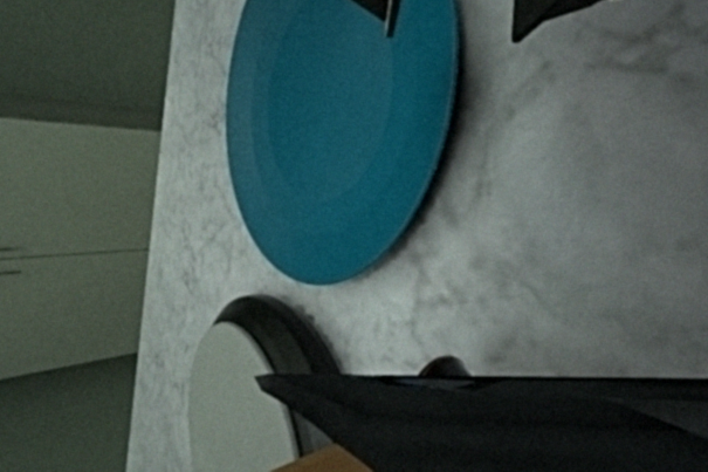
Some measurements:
In this camera frame, is pixel (359, 370) above or below where the gripper is pointing, i.e. should it move up or down? Answer in a sentence. -> For the jaws to point directly at pixel (359, 370), the camera frame direction is down.
how far ahead of the gripper tips is pixel (359, 370) along its axis
In inches, please. No need to be exact. Answer in a sentence. -> Ignoring sideways offset, pixel (359, 370) is ahead of the fingertips along the gripper's pointing direction by 5 inches.
Would you say pixel (359, 370) is left or right of the gripper? Answer in a sentence. -> For alignment with pixel (359, 370), the direction of travel is left.
